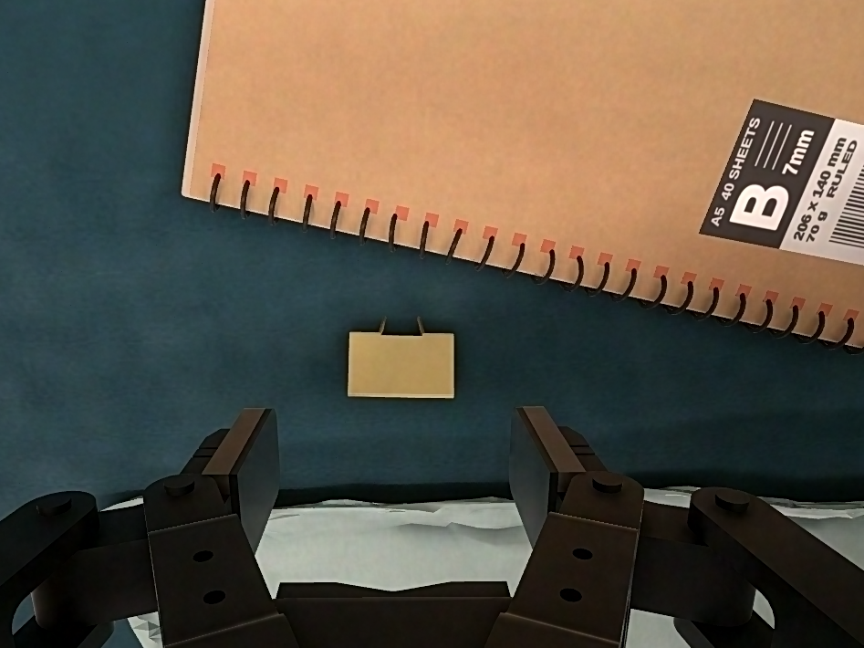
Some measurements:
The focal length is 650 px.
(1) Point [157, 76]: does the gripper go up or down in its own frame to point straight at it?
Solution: Up.
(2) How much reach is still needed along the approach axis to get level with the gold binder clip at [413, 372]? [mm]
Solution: Roughly 47 mm.
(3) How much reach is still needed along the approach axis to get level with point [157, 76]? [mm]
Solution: Roughly 50 mm.
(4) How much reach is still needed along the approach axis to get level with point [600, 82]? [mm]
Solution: Roughly 42 mm.
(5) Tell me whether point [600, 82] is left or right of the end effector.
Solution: Right.
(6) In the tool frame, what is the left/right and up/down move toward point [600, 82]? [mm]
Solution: Right: 54 mm and up: 85 mm.
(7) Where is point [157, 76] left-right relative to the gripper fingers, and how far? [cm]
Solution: Left: 6.4 cm.
